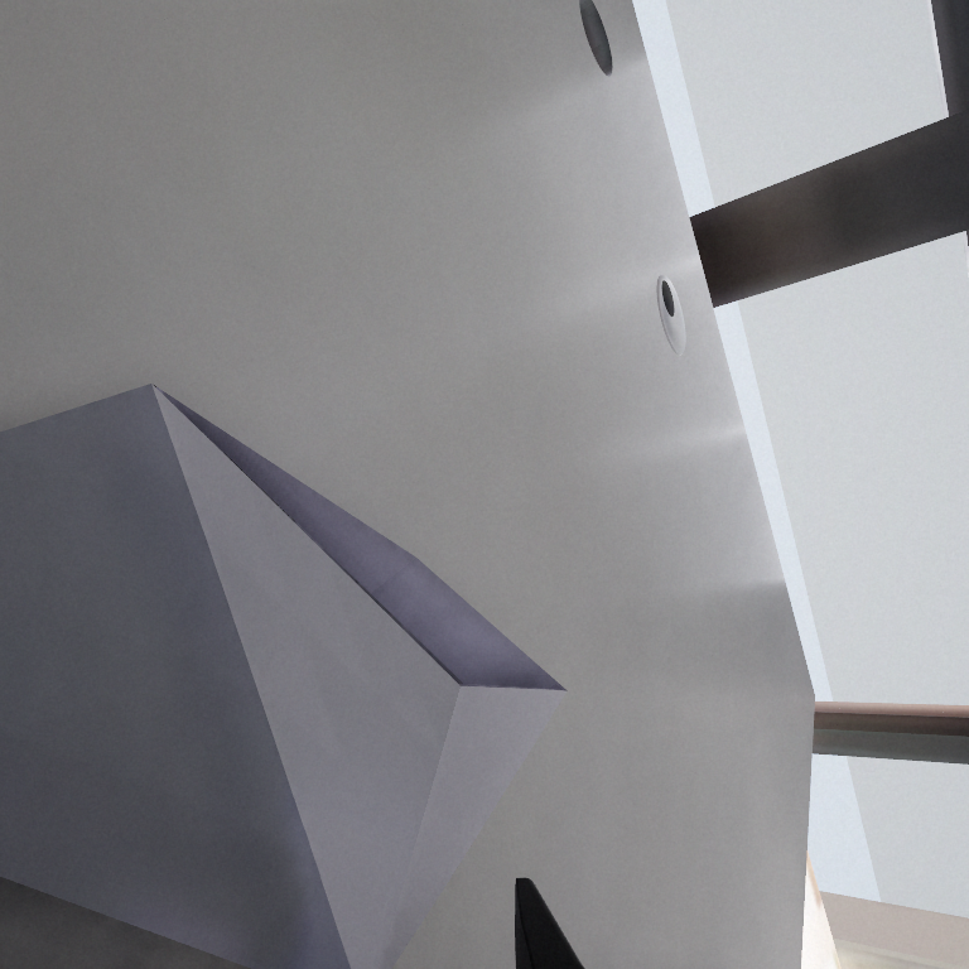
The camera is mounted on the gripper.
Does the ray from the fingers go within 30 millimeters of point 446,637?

No.

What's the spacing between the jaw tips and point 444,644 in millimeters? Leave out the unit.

54

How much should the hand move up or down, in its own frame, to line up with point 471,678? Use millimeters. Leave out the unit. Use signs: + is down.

-44

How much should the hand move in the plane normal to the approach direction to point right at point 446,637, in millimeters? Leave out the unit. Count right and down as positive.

-1, -55

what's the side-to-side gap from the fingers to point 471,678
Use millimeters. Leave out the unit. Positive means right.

4

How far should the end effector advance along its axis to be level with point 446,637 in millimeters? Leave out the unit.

5

